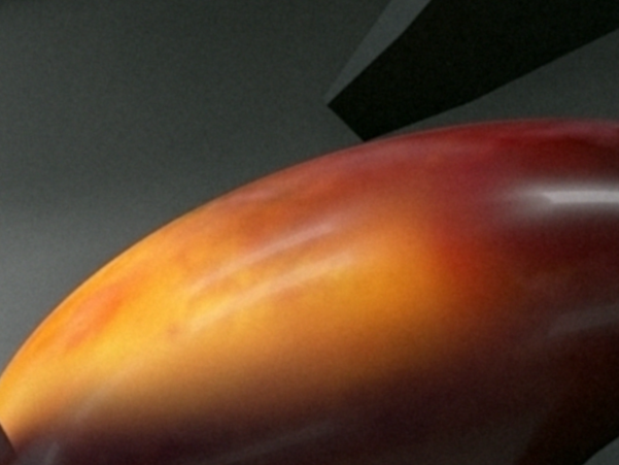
Query: The spot at x=175, y=0 and the spot at x=600, y=374: which one is nearer to the camera?
Result: The spot at x=600, y=374 is closer to the camera.
Query: Where along the depth axis is the spot at x=339, y=385, counting from the camera?
Result: 555 millimetres.
Query: How far do you reckon the spot at x=593, y=402 is from the spot at x=557, y=295?
Result: Approximately 14 millimetres.
